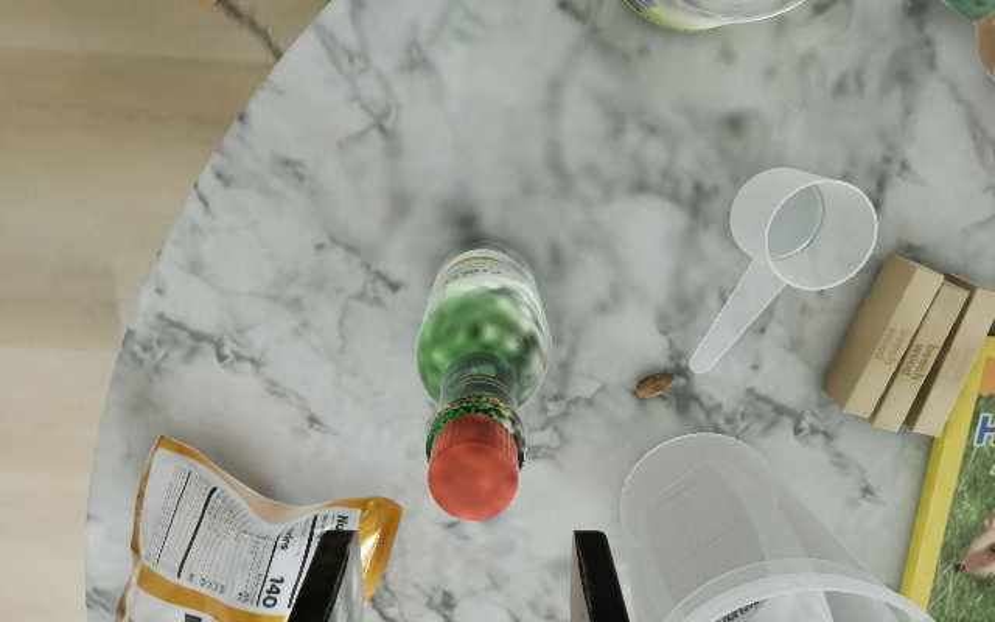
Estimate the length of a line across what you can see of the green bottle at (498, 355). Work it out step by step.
True size ≈ 4.9 cm
Edges: (415, 347), (550, 361)
Apparent size = √((550 - 415)² + (361 - 347)²) = 136 px
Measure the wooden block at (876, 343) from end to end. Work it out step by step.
True size ≈ 7.6 cm
Edges: (842, 410), (918, 263)
Apparent size = √((918 - 842)² + (410 - 263)²) = 165 px
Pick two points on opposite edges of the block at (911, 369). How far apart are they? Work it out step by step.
True size ≈ 7.5 cm
Edges: (878, 427), (959, 287)
Apparent size = √((959 - 878)² + (427 - 287)²) = 162 px
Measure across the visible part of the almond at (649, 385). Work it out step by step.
True size ≈ 2.0 cm
Edges: (637, 392), (672, 374)
Apparent size = √((672 - 637)² + (392 - 374)²) = 39 px
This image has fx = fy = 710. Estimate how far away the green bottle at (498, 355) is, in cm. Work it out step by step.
Distance = focal length · true size / apparent size = 710 · 4.9 / 136 = 25.6 cm
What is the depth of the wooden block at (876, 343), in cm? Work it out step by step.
Distance = focal length · true size / apparent size = 710 · 7.6 / 165 = 32.7 cm
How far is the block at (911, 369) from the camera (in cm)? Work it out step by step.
Distance = focal length · true size / apparent size = 710 · 7.5 / 162 = 32.9 cm
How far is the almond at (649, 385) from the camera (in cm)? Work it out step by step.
Distance = focal length · true size / apparent size = 710 · 2.0 / 39 = 36.4 cm
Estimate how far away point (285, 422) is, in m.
0.37
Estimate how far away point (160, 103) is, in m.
1.04
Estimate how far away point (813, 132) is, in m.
0.33
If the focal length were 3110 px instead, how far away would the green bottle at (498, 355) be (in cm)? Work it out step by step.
Distance = focal length · true size / apparent size = 3110 · 4.9 / 136 = 112.1 cm
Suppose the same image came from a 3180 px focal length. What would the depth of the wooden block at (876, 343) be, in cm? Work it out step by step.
Distance = focal length · true size / apparent size = 3180 · 7.6 / 165 = 146.5 cm
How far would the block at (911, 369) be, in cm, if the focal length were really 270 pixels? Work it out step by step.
Distance = focal length · true size / apparent size = 270 · 7.5 / 162 = 12.5 cm
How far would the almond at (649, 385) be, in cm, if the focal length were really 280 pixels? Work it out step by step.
Distance = focal length · true size / apparent size = 280 · 2.0 / 39 = 14.4 cm
